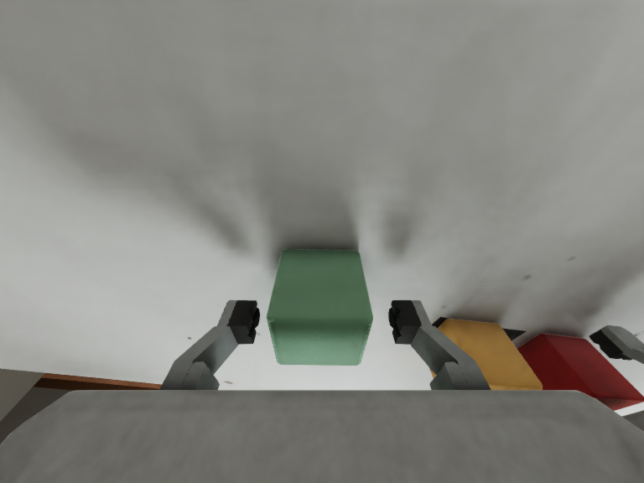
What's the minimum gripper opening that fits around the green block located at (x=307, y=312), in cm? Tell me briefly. Maybe 4.7 cm.
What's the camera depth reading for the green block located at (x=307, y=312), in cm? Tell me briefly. 9.5 cm or so.
